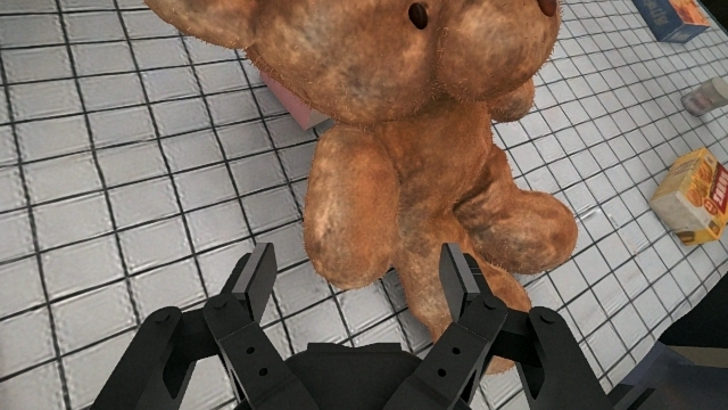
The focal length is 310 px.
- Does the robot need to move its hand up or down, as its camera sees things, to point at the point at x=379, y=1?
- Up.
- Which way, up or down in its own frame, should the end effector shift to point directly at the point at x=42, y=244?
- Down.
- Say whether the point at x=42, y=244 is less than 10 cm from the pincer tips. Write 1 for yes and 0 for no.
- 0
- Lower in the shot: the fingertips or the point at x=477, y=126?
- The fingertips.
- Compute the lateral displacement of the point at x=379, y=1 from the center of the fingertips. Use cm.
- 1.1 cm right.
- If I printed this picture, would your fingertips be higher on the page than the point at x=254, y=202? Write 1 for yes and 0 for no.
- 0.
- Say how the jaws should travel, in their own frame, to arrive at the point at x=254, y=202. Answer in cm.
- 9.8 cm left; 3.4 cm down; 12.0 cm forward.
